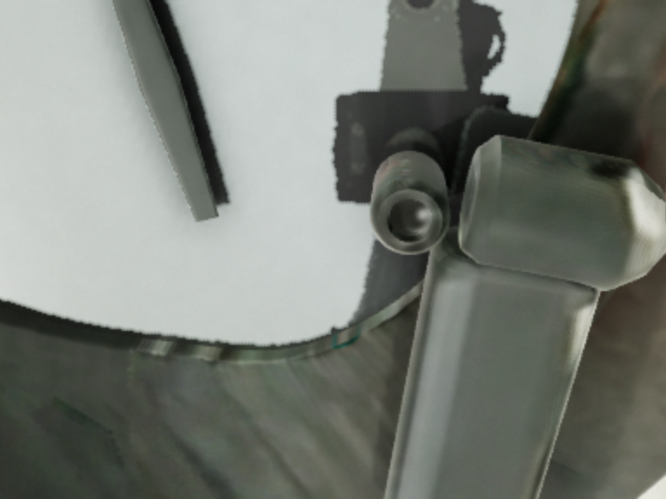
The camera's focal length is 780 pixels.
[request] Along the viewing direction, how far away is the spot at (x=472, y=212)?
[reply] around 18.7 centimeters
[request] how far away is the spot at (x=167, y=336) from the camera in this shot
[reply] around 25.1 centimeters
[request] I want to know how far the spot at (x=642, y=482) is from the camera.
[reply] around 24.8 centimeters
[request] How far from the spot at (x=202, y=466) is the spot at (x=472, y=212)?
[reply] around 13.3 centimeters
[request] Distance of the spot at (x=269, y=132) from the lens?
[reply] around 22.3 centimeters
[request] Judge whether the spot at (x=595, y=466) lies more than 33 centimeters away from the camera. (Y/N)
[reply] N
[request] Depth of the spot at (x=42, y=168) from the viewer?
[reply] around 23.3 centimeters
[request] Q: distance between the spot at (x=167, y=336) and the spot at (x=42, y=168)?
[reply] around 6.4 centimeters
